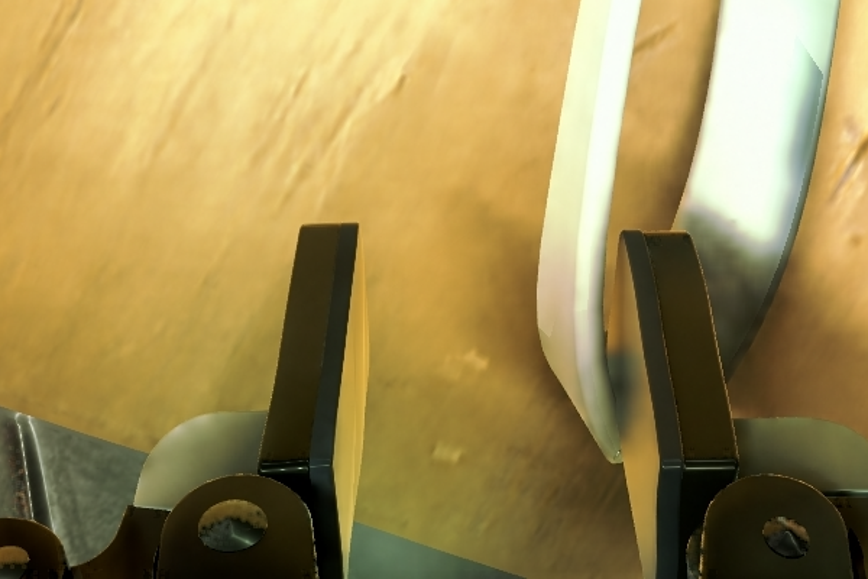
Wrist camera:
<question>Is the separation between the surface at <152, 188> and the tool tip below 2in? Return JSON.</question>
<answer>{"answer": false}</answer>
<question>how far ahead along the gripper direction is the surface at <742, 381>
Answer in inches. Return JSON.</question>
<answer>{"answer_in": 1.2}</answer>
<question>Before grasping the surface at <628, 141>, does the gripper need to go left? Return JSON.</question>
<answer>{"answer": false}</answer>
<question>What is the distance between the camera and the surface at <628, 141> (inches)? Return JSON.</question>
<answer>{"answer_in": 7.8}</answer>
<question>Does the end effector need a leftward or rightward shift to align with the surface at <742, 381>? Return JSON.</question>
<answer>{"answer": "right"}</answer>
